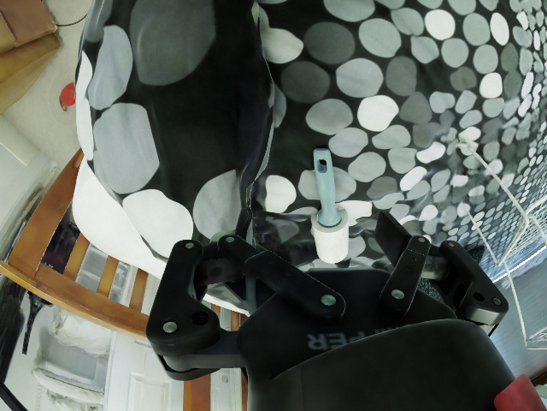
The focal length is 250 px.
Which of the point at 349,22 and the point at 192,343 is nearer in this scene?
the point at 192,343

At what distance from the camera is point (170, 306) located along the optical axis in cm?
7.2

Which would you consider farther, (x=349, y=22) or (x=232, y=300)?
(x=232, y=300)

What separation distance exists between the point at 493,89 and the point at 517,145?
0.650ft

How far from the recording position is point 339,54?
0.225 metres

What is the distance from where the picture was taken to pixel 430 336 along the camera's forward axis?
0.117 ft

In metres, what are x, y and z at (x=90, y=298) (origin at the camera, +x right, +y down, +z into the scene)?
(-0.443, 0.224, 0.451)

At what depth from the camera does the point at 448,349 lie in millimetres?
32

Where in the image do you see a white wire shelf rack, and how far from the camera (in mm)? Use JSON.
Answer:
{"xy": [505, 255], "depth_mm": 303}

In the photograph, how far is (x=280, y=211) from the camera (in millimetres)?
388

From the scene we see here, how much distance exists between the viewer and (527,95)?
8.69 inches

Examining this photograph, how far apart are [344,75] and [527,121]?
39.0 cm

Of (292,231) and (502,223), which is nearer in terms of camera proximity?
(292,231)

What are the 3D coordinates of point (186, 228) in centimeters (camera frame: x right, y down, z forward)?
(-12.0, 3.1, 32.7)

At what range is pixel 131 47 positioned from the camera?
0.211 meters

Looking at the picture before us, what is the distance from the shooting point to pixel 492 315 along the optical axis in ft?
0.210

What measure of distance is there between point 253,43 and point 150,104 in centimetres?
12.8

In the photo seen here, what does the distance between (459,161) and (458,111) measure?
12.5cm
